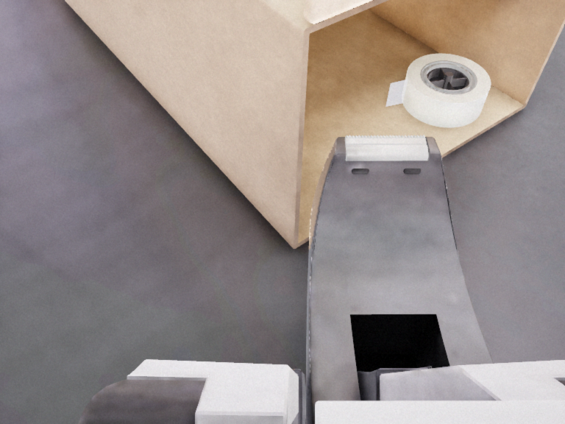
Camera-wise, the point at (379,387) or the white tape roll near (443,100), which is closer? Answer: the point at (379,387)
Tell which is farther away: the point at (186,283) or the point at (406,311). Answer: the point at (186,283)
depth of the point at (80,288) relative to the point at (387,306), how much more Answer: 8.3cm
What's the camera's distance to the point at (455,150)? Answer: 30.1cm
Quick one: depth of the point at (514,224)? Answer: 26.6cm
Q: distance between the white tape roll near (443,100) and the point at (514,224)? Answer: 8.1cm
